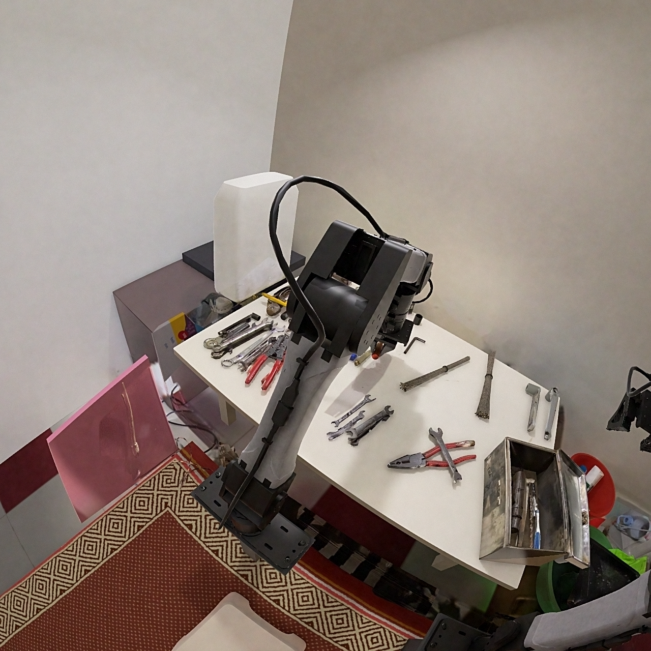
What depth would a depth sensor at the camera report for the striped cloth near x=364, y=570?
Looks like 67.9 cm.

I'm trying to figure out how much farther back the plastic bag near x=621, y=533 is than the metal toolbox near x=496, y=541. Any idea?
The plastic bag near x=621, y=533 sits 25.7 cm further back.

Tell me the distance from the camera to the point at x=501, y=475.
Depth: 52.2 cm.

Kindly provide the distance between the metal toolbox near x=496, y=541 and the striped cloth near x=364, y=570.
Looks like 40.4 cm.

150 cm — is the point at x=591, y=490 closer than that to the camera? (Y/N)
Y

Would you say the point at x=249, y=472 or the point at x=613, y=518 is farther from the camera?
The point at x=613, y=518 lies farther out.

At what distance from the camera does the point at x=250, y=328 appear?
81.0 cm, roughly.

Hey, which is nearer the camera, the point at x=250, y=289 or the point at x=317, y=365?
That's the point at x=317, y=365.

